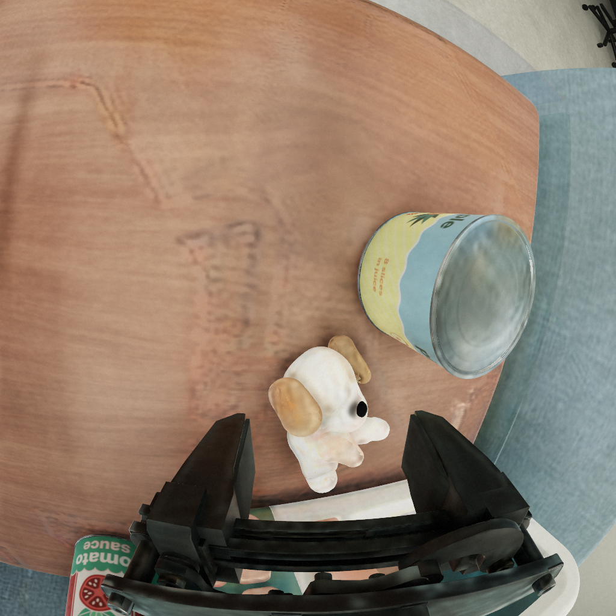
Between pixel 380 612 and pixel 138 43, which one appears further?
pixel 138 43

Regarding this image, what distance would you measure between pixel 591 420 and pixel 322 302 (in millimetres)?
240

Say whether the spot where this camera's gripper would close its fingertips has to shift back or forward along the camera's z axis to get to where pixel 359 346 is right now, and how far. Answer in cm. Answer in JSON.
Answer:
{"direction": "forward", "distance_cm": 5.3}

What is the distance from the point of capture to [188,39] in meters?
0.091

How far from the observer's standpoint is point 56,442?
11.3cm

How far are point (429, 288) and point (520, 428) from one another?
0.740ft

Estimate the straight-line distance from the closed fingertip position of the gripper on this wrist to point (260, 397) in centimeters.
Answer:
5.1

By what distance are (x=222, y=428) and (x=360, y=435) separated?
7.3cm

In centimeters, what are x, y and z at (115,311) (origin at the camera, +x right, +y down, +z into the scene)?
(-7.7, 0.2, 11.2)

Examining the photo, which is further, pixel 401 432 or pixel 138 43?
pixel 401 432

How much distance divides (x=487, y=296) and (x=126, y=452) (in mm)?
175

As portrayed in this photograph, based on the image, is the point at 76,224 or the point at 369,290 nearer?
the point at 76,224

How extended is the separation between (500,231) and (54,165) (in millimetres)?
174

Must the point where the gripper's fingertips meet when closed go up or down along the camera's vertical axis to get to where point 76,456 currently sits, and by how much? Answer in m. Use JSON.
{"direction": "down", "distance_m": 0.030}

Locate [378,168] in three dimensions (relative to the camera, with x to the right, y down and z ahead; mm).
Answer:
(32, -64, 134)

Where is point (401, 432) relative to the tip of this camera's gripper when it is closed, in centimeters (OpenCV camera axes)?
(5.1, 3.3, 8.1)

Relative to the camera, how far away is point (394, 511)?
160 millimetres

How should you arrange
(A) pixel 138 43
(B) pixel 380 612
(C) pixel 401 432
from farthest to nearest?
(C) pixel 401 432
(A) pixel 138 43
(B) pixel 380 612

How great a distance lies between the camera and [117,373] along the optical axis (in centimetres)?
11.8

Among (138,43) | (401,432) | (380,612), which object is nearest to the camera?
(380,612)

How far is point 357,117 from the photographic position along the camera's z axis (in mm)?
124

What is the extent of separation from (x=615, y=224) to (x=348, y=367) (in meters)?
0.229

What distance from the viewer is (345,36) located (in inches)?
4.36

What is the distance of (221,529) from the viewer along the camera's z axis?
0.175 feet

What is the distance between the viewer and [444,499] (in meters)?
0.065

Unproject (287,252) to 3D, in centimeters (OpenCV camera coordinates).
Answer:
(-0.8, -2.3, 13.0)

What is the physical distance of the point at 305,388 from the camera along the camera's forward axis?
121 mm
